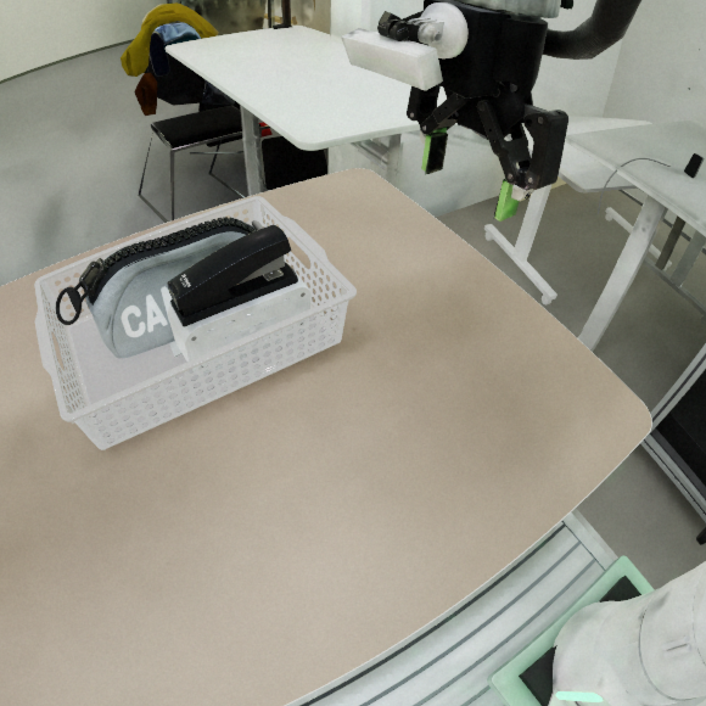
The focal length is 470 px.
How far is the black stapler at pixel (209, 289) from where the picture was taken? Answer: 15.4 in
Depth of the white basket at pixel (151, 399) from the viewer? Answer: 15.0 in
Quick one: the point at (402, 304) nearer the lens than the point at (265, 646)? Answer yes or no. Answer: No
